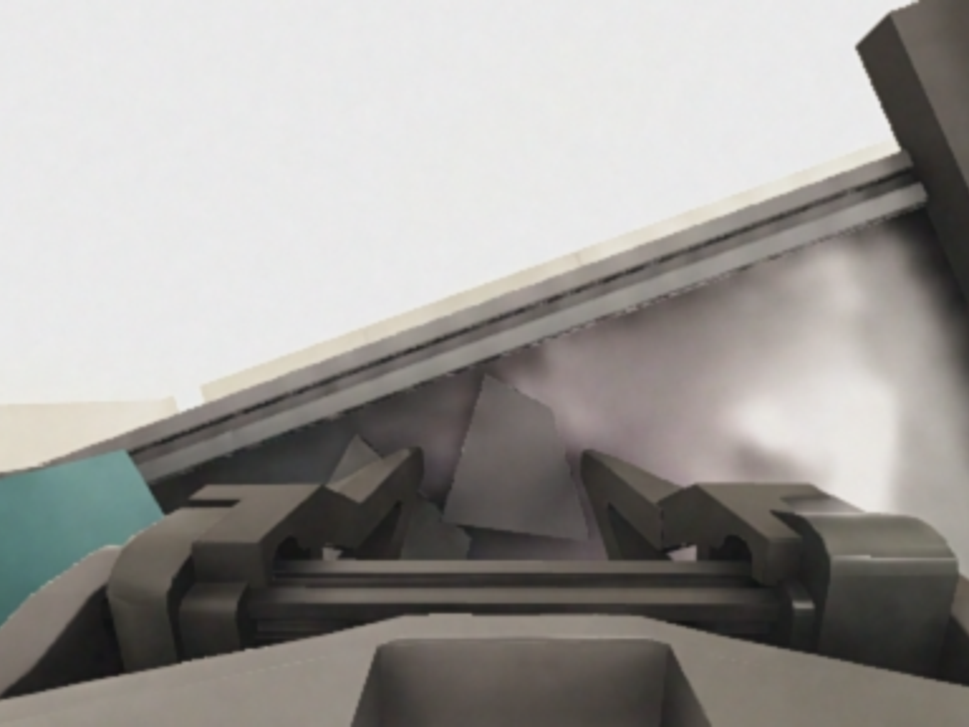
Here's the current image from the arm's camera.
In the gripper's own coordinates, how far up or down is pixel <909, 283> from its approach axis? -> That's 6.9 centimetres up, gripper frame.
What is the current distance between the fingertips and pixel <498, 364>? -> approx 4.2 centimetres
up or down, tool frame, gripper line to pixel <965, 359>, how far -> Target offset 4.0 centimetres up.
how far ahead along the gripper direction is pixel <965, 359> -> Around 1.4 centimetres to go.
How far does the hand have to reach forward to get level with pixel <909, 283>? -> 2.2 centimetres forward.
